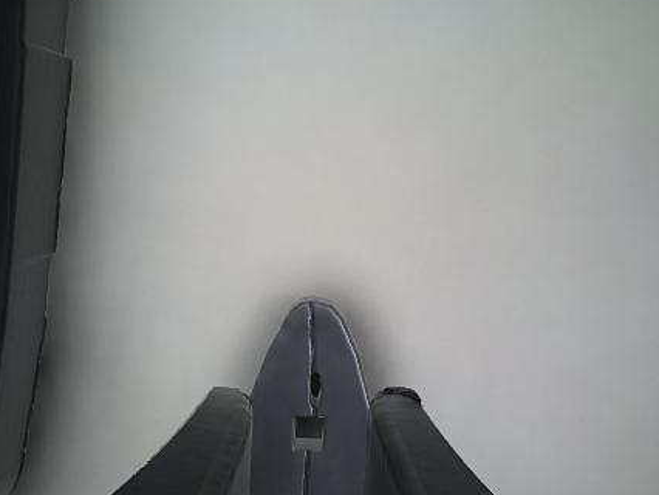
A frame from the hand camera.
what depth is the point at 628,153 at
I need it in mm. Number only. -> 185
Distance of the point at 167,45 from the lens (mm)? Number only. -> 183
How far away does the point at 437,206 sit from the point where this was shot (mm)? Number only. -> 185
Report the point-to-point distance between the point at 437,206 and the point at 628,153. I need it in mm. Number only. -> 39
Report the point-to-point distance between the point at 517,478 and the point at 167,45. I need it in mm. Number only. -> 109
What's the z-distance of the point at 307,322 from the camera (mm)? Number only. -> 176
